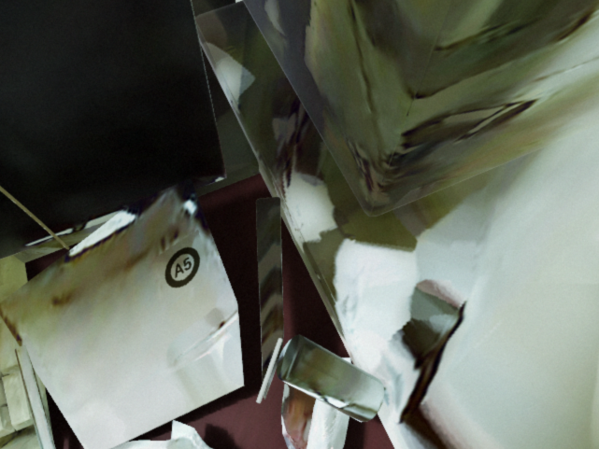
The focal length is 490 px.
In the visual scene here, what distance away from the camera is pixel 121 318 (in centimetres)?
33.5

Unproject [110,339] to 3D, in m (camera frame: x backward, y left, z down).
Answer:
(-0.333, 0.135, 0.082)

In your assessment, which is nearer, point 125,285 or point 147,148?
point 147,148

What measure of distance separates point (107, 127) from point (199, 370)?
174 millimetres

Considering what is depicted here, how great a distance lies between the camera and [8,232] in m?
0.31

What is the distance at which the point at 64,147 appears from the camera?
0.27 meters

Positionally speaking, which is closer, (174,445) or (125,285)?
(174,445)

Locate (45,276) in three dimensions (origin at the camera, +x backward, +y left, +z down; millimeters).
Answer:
(-336, 185, 38)

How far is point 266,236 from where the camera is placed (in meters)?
0.30

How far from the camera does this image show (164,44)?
236 mm

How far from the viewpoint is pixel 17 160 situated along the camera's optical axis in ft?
0.85

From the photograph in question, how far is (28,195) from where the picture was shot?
28.9 cm

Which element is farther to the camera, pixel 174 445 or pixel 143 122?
pixel 174 445

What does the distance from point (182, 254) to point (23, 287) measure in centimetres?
11.8

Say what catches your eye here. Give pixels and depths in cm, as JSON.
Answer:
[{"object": "flat paper booklet", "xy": [149, 361], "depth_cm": 33.2}, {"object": "shiny container", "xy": [355, 395], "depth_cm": 29.8}]

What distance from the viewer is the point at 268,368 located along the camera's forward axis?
0.27m

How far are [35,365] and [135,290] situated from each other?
0.09 meters

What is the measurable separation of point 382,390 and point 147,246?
0.19m
